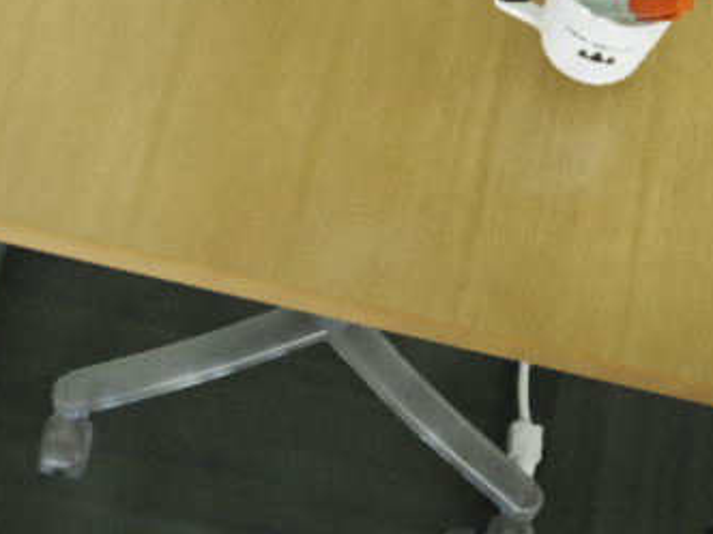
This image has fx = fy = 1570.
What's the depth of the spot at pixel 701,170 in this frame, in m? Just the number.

1.13

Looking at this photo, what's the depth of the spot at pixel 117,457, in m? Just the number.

1.76

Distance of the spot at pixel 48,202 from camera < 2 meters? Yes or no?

yes

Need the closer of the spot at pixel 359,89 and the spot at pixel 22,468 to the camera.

spot at pixel 359,89

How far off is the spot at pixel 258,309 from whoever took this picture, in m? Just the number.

1.86

